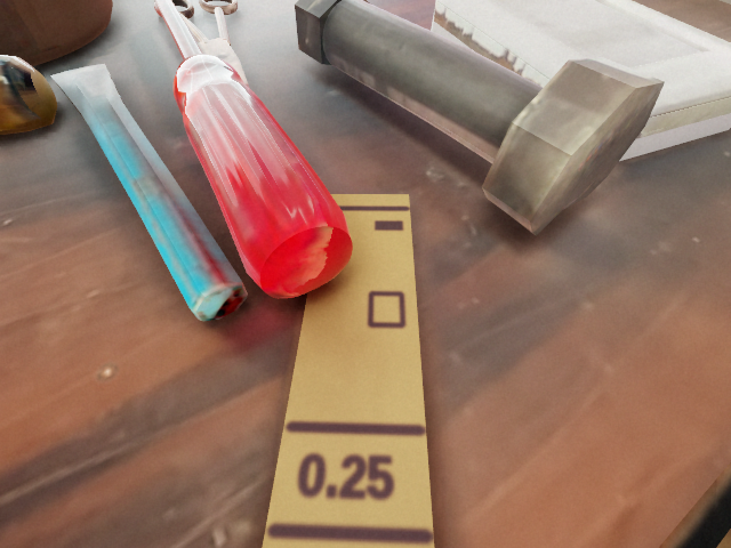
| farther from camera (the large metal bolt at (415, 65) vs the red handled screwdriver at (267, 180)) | large metal bolt |
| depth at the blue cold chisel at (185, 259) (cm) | 9.0 |
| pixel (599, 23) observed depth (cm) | 18.0 |
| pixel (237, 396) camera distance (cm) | 8.4 |
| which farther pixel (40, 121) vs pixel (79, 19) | pixel (79, 19) |
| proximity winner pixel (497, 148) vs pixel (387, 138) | pixel (497, 148) |
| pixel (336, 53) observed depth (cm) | 14.8 |
